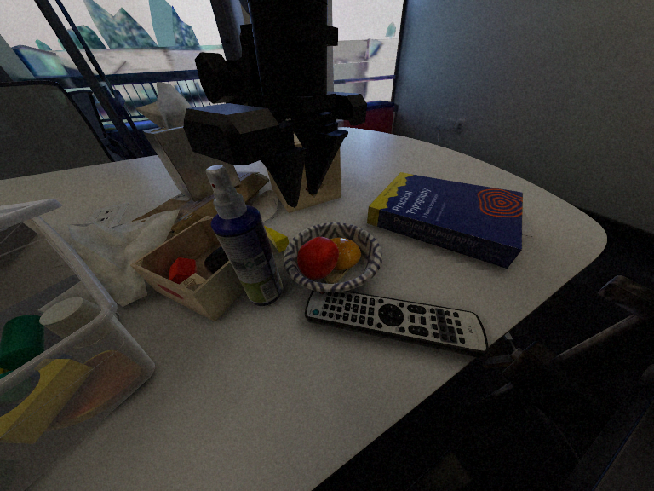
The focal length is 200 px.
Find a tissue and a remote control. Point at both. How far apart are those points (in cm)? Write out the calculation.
Tissue: pixel (169, 94), depth ~ 38.1 cm
Remote control: pixel (385, 323), depth ~ 23.9 cm
Offset in the image plane ~ 52.0 cm
Depth offset = 38.1 - 23.9 = 14.2 cm
Total distance = sqrt(offset in the image plane**2 + depth offset**2) = sqrt(52.0**2 + 14.2**2) = 53.9 cm
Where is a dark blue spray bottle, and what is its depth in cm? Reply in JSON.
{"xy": [259, 270], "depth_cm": 24.7}
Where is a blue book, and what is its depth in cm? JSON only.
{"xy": [448, 215], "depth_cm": 36.2}
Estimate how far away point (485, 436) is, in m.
0.715
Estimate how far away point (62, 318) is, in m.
0.232
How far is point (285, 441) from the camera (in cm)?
18.5
